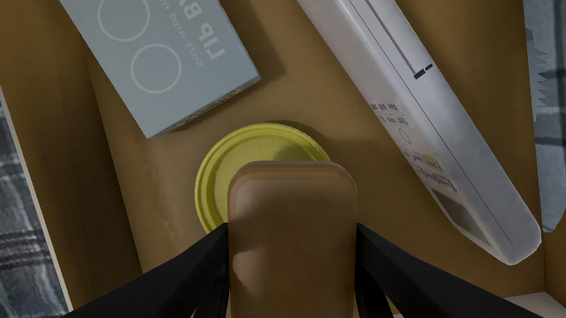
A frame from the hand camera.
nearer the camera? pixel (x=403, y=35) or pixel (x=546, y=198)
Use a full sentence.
Weighing pixel (x=403, y=35) against pixel (x=546, y=198) for camera distance, the nearer is pixel (x=403, y=35).
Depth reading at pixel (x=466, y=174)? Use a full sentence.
In camera coordinates, pixel (x=466, y=174) has a depth of 9.7 centimeters.
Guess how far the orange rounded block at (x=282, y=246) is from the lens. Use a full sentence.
The estimated depth of the orange rounded block at (x=282, y=246) from the camera is 10.1 centimeters.
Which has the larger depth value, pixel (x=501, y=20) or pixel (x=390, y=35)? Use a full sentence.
Seen from the camera, of pixel (x=501, y=20) and pixel (x=390, y=35) the further one is pixel (x=501, y=20).
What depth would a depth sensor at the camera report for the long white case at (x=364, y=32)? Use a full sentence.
The distance from the camera to the long white case at (x=364, y=32) is 9.0 centimeters.
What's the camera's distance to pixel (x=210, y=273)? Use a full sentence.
Along the camera's viewing axis, pixel (x=210, y=273) is 8.2 centimeters out.
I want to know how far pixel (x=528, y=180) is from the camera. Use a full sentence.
The range from the camera to pixel (x=528, y=180) is 13.5 centimeters.
